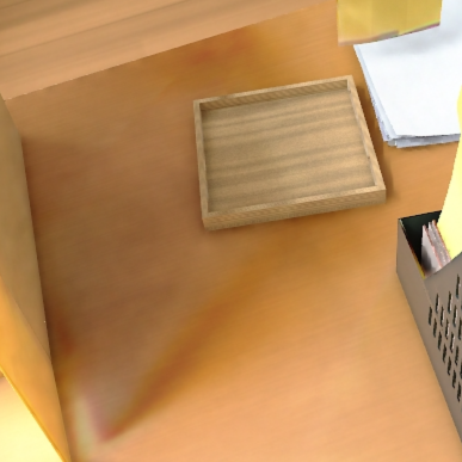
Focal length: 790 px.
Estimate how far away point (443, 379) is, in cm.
79.8
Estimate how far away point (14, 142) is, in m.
1.101
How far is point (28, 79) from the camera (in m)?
2.542
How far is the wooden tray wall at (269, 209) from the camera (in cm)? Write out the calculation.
Real span ≈ 21.4 cm
Edges: (209, 219), (379, 192)
Span in pixels = √((379 - 209)² + (219 - 192)²) = 172 px
Distance = focal length × real span / span in pixels = 790 × 21.4 / 172 = 98.3 cm
